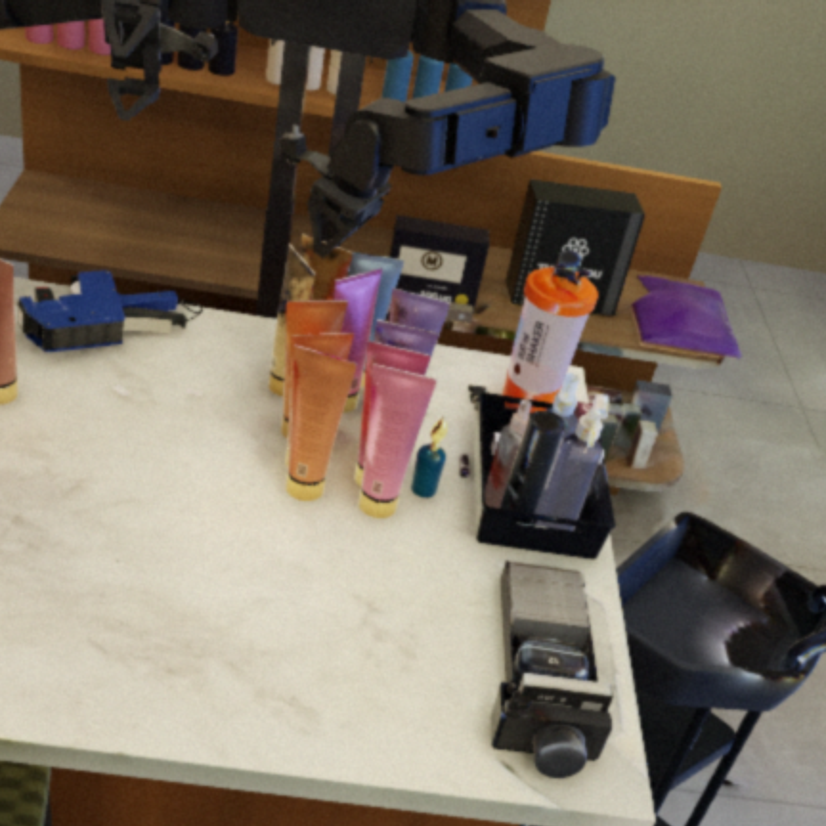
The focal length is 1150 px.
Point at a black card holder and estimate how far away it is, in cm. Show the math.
Pixel: (530, 727)
Edge pixels: (491, 717), (602, 752)
Apparent size = √((602 - 491)² + (752 - 717)²) = 116 px
True size ≈ 11.4 cm
Depth = focal length × true size / apparent size = 1150 × 11.4 / 116 = 113.0 cm
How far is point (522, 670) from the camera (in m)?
1.18
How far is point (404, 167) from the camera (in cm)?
133.5
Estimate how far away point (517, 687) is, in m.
1.14
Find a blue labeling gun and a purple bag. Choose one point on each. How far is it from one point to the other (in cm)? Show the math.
Blue labeling gun: at (77, 318), depth ≈ 150.8 cm
Purple bag: at (691, 326), depth ≈ 276.2 cm
Offset in the image plane ≈ 111.5 cm
Depth offset = 276.2 - 150.8 = 125.4 cm
Distance = √(offset in the image plane² + depth offset²) = √(111.5² + 125.4²) = 167.8 cm
